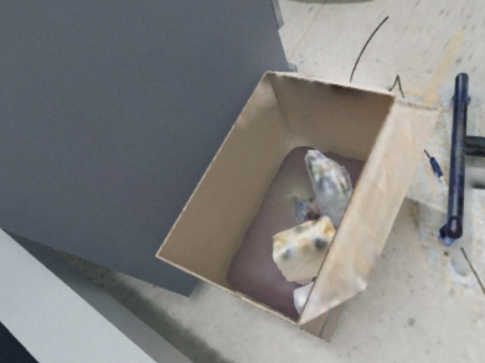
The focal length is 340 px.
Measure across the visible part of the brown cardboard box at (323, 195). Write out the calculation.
True size ≈ 35.8 cm
Edges: (222, 144), (390, 229)
Apparent size = √((390 - 222)² + (229 - 144)²) = 188 px
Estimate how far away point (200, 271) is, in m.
0.721
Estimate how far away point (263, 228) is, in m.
0.810
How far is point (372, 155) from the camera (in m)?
0.577
